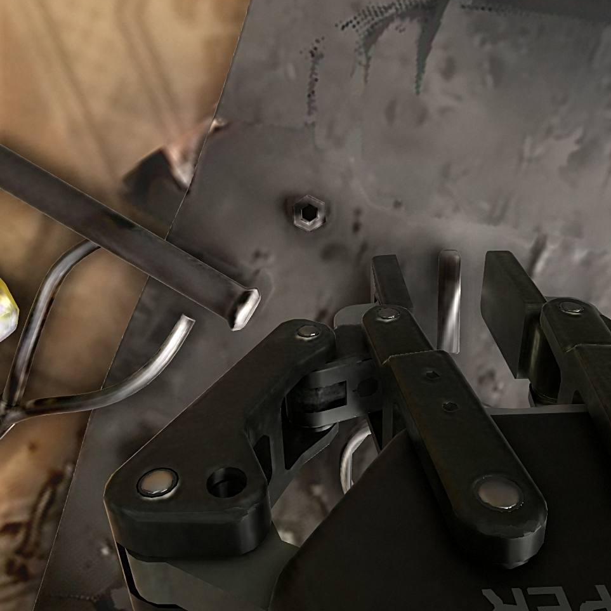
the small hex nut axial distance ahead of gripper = 1.4 cm
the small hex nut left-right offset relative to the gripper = 4.0 cm to the left
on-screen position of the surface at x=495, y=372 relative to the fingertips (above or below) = below
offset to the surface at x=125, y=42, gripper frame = 9.7 cm to the left; 6.6 cm up; 3.9 cm forward
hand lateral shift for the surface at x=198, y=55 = 7.4 cm to the left
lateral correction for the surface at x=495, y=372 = 2.4 cm to the right
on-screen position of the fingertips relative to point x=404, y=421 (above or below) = above
